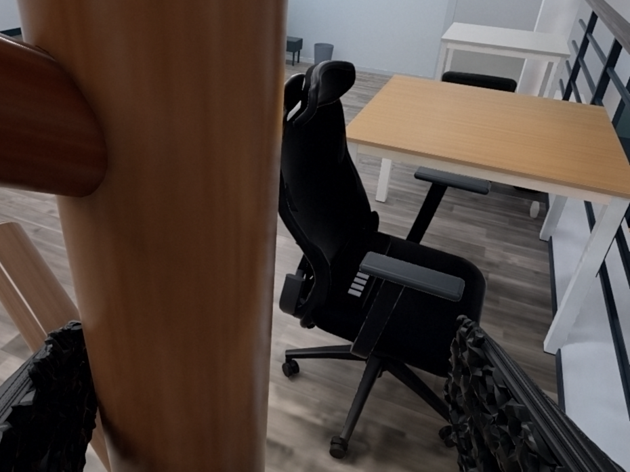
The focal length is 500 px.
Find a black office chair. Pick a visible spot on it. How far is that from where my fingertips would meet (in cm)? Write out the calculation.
Where the fingertips would meet: at (271, 338), depth ≈ 10.3 cm
Black office chair: at (373, 274), depth ≈ 121.1 cm
Forward = object depth − fingertip depth = 121.1 − 10.3 = 110.8 cm
Right of the fingertips ≈ 22.1 cm
Down from the fingertips ≈ 12.5 cm
Total distance = √(forward² + right² + down²) = √(110.8² + 22.1² + 12.5²) = 113.7 cm
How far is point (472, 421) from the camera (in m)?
0.09
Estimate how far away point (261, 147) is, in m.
0.06
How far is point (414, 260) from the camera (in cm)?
169.3
